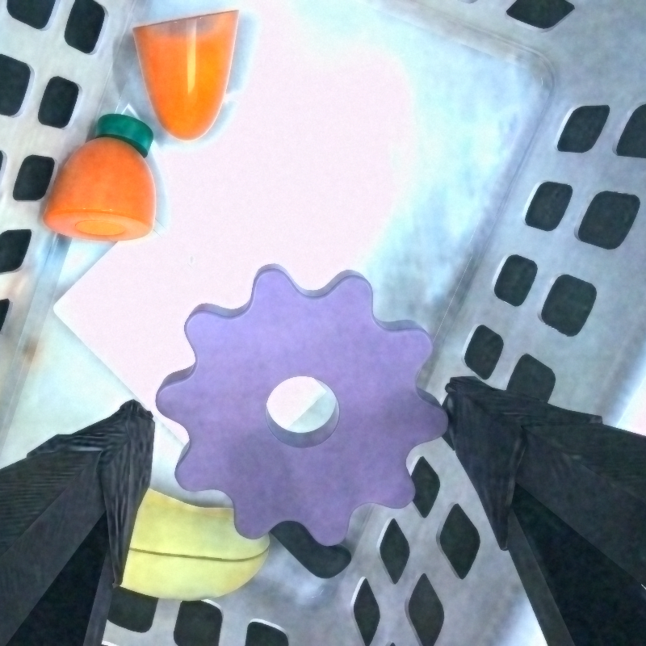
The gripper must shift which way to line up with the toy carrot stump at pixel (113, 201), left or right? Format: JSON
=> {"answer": "left"}
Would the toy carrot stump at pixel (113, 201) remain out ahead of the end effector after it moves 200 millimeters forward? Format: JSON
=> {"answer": false}
